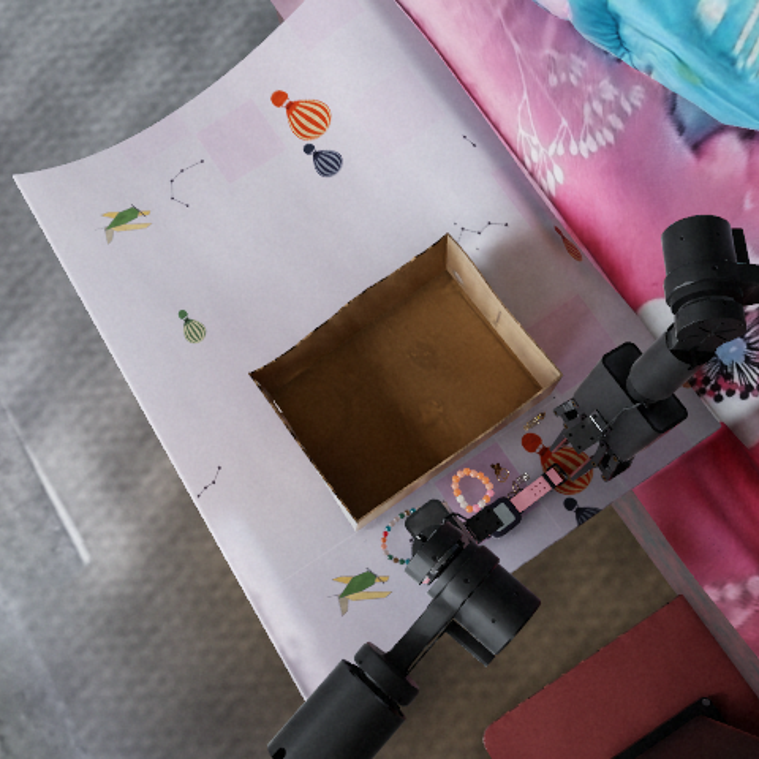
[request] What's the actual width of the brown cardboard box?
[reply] About 0.3 m.
